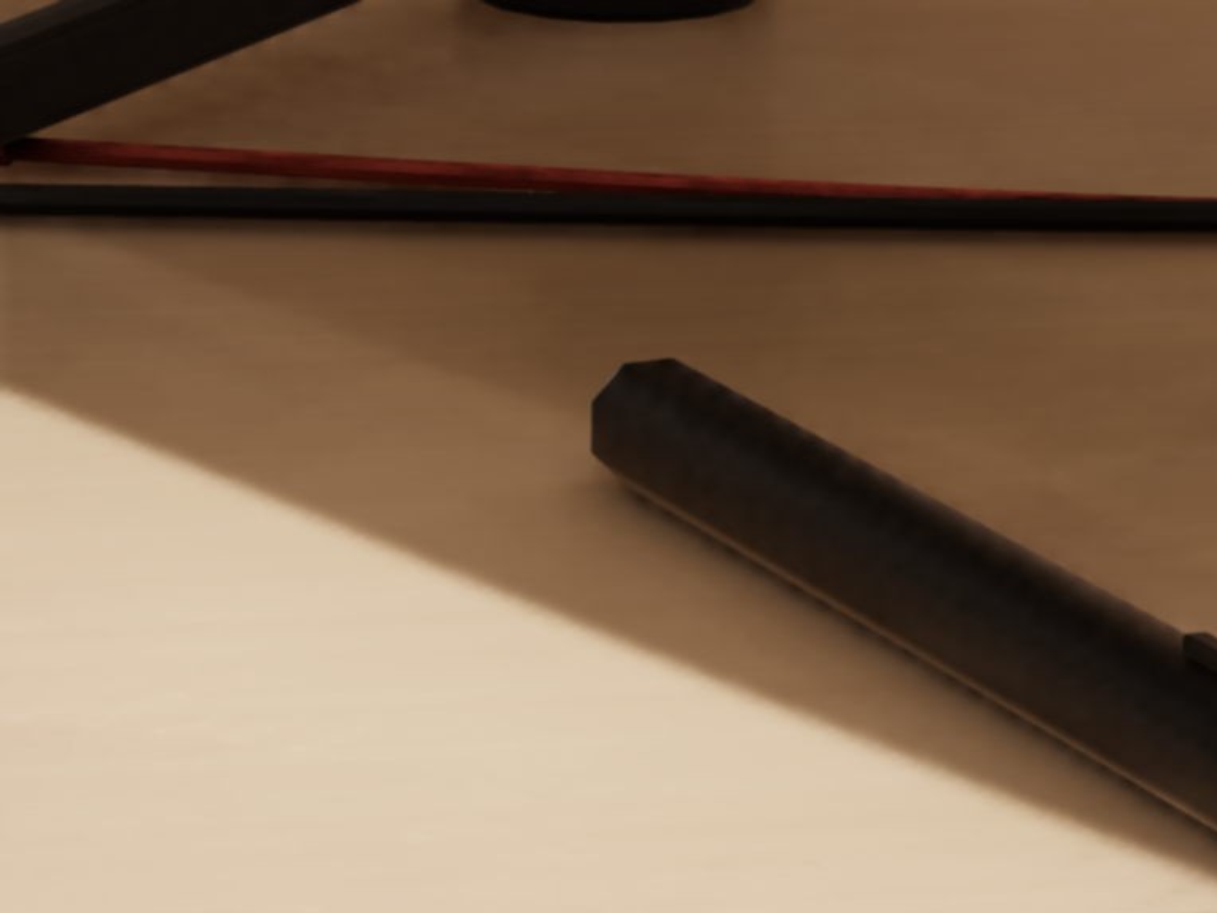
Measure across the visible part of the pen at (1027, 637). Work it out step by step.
Actual span ≈ 1.5 cm
Opposite edges: (992, 699), (1067, 570)
Apparent span = √((1067 − 992)² + (699 − 570)²) = 149 px
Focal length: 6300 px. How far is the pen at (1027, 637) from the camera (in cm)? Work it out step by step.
Depth = focal length × actual span ÷ apparent span = 6300 × 1.5 ÷ 149 = 63.4 cm
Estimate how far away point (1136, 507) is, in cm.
69.3
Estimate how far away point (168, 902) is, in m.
0.565
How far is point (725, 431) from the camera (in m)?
0.669
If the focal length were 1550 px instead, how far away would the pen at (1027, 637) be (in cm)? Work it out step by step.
Depth = focal length × actual span ÷ apparent span = 1550 × 1.5 ÷ 149 = 15.6 cm
